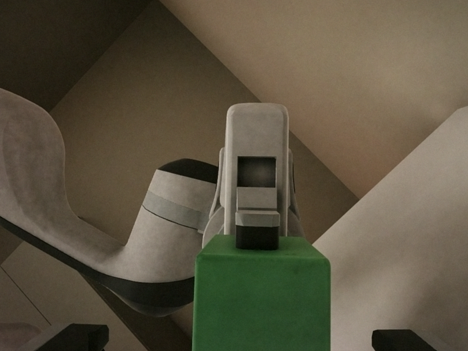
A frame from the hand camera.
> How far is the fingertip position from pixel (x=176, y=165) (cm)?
23.4 centimeters
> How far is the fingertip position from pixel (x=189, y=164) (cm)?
23.2 centimeters
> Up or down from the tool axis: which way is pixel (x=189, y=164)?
up
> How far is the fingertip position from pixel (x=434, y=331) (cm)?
24.7 centimeters
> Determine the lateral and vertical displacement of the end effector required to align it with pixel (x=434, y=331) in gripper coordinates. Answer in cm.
17.0 centimeters right, 7.7 centimeters down
